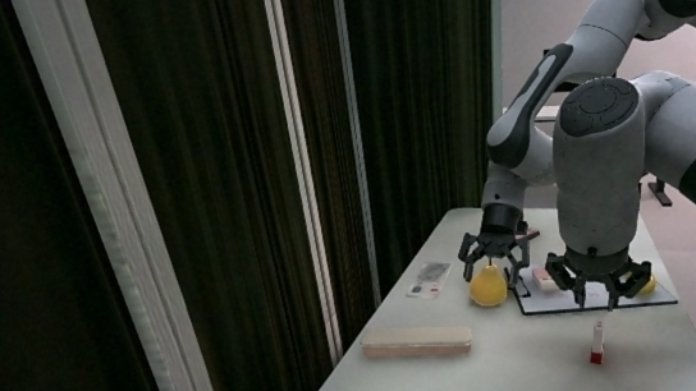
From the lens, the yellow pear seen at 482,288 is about 33.9 inches away.
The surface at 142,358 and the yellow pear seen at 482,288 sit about 22.4 inches from each other.
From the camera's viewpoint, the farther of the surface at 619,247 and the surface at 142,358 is the surface at 142,358.
